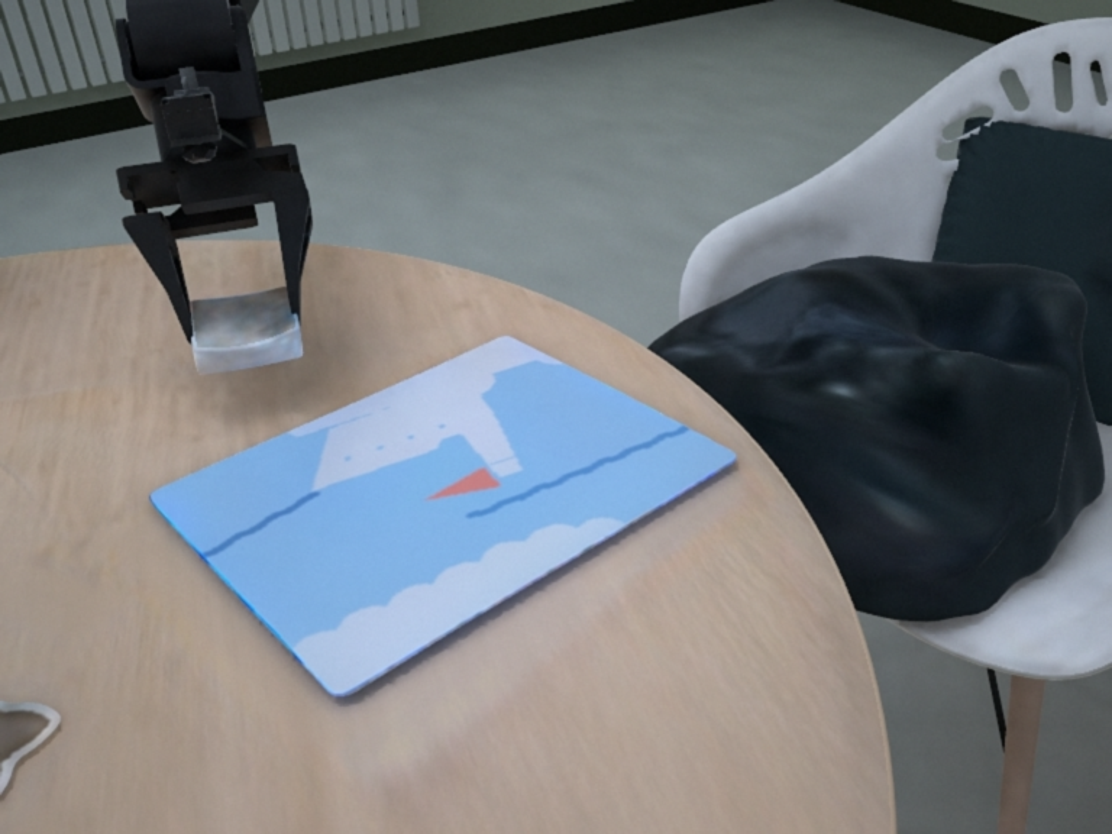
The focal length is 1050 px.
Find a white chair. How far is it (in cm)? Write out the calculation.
Location: (805, 219)
Endpoints: (873, 136), (937, 234)
Apparent span = √((937 − 873)² + (234 − 136)²) = 117 px
Real span ≈ 13.9 cm
Depth = focal length × real span / apparent span = 1050 × 13.9 / 117 = 124.7 cm
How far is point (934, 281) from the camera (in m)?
1.050
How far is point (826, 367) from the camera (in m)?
0.910
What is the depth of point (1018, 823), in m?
1.042
